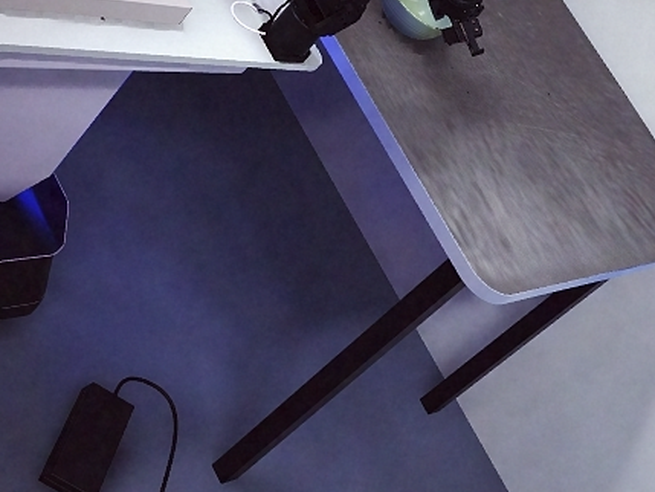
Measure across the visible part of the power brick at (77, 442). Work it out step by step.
Actual size: about 9.4 cm
Endpoints: (59, 434), (112, 459)
Size in pixels = sqrt((112 - 59)^2 + (459 - 434)^2) = 59 px
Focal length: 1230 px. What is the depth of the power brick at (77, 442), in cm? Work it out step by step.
Distance from the camera = focal length * actual size / size in pixels = 1230 * 9.4 / 59 = 196.0 cm
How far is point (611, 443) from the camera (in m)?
2.53
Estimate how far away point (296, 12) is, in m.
1.67
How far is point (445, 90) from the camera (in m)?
1.97
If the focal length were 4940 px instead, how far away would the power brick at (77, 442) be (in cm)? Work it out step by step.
Distance from the camera = focal length * actual size / size in pixels = 4940 * 9.4 / 59 = 787.1 cm
